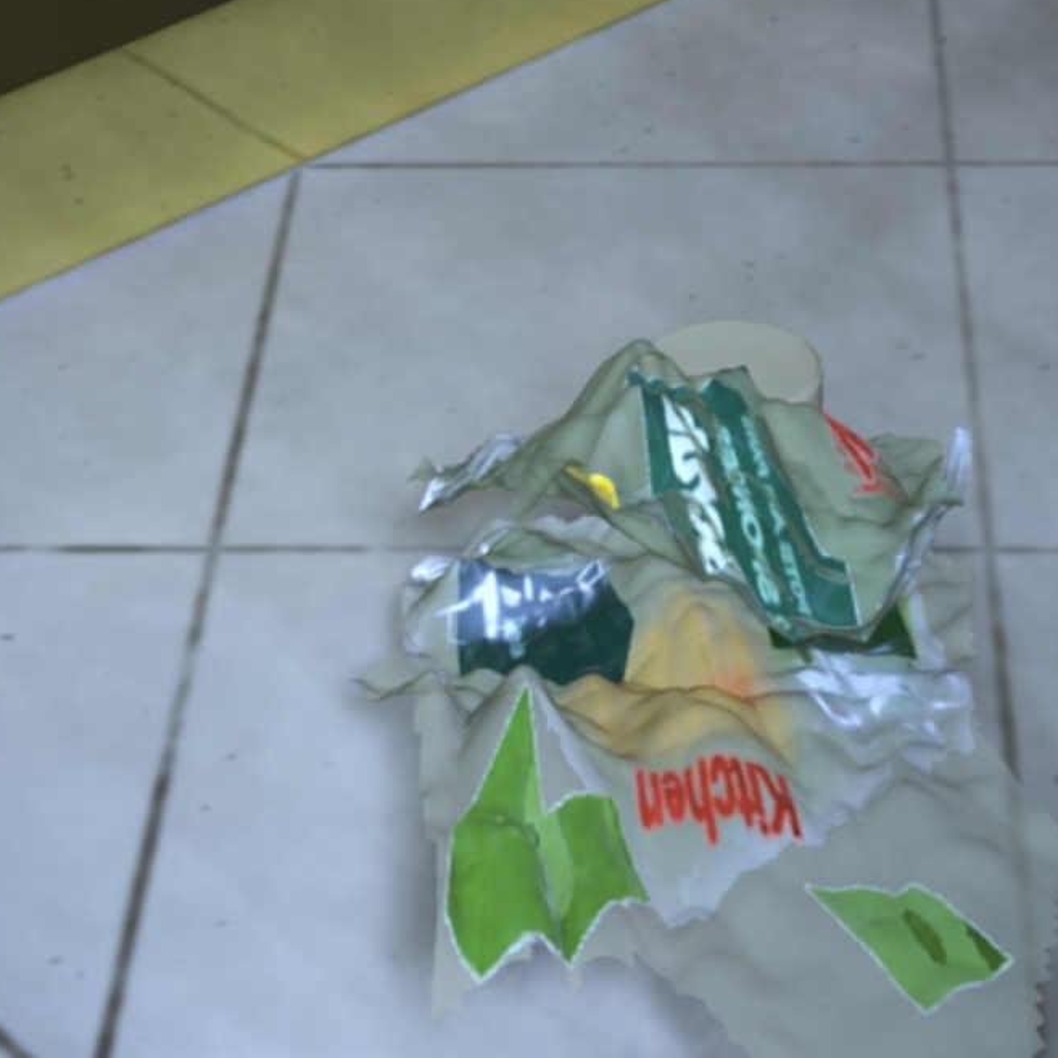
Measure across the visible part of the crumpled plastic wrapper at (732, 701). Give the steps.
Physical size ≈ 7.6 cm
Edges: (380, 661), (977, 730)
Size in pixels = √((977 - 380)² + (730 - 661)²) = 601 px
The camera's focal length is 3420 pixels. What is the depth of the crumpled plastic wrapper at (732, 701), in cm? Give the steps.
Distance from the camera = focal length · physical size / size in pixels = 3420 · 7.6 / 601 = 43.2 cm
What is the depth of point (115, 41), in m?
2.216
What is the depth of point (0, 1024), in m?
0.401
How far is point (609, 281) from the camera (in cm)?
53.6
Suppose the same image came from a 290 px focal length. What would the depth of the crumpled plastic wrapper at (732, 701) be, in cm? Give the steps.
Distance from the camera = focal length · physical size / size in pixels = 290 · 7.6 / 601 = 3.7 cm
